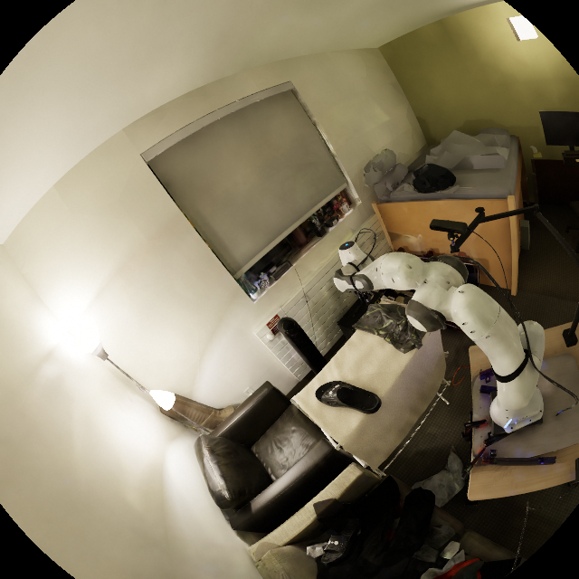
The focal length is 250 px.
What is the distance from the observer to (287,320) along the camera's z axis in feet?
6.072

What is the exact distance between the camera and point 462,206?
1.625 m

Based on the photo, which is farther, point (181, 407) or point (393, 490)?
point (181, 407)

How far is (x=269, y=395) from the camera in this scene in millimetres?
1737

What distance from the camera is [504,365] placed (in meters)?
0.408

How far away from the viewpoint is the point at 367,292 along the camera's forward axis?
108.9 cm

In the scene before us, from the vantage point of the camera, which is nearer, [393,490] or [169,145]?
[393,490]

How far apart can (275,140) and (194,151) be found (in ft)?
2.260

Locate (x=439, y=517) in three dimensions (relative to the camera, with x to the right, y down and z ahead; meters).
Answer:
(0.716, 1.092, 0.663)

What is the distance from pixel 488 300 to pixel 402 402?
0.706 m

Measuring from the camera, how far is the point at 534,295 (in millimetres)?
1507

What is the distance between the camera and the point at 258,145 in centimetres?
175.8

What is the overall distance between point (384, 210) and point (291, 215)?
1.041m

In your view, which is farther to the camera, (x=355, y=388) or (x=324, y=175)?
(x=324, y=175)

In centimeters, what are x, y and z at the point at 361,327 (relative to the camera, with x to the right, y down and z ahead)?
(36.1, 18.9, 120.2)

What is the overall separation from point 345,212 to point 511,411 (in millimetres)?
2225

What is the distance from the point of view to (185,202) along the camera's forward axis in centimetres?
157.7
